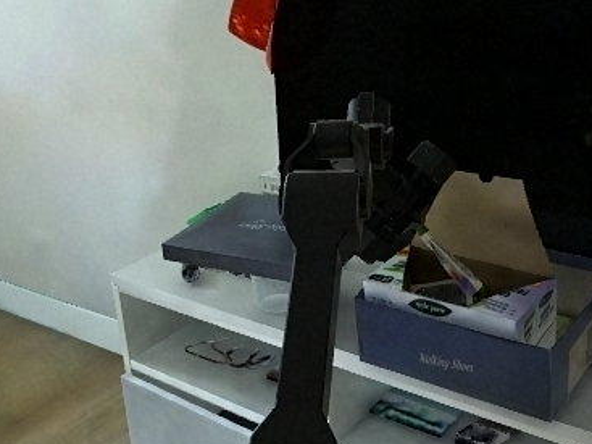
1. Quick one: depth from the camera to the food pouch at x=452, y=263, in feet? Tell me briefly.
Depth: 3.9 feet.
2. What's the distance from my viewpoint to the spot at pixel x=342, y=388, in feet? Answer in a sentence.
I'd say 4.7 feet.
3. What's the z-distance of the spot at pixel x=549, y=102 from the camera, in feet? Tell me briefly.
Close to 4.1 feet.
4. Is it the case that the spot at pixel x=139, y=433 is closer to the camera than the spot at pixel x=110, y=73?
Yes
